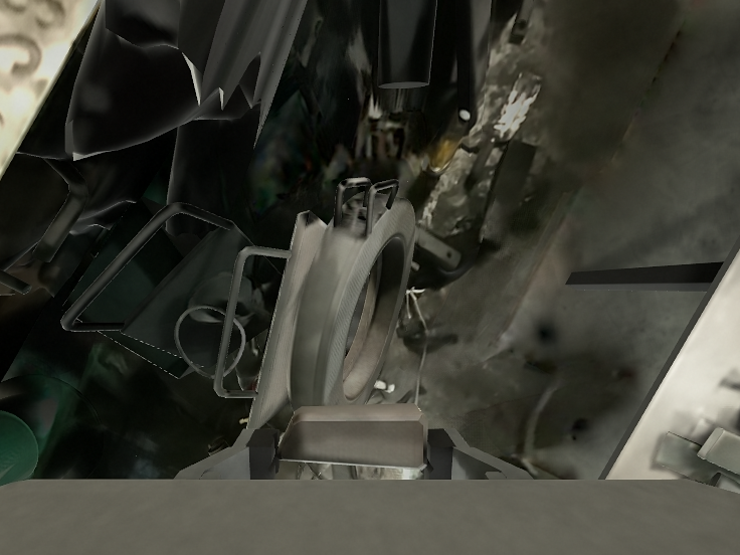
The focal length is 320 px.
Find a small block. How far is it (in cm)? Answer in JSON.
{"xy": [315, 436], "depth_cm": 12.5}
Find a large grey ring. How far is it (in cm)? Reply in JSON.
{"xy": [376, 251], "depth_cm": 54.6}
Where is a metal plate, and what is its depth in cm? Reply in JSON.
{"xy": [273, 380], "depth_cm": 47.8}
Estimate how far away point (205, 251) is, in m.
0.415
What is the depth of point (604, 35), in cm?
84.9
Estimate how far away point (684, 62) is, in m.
0.847
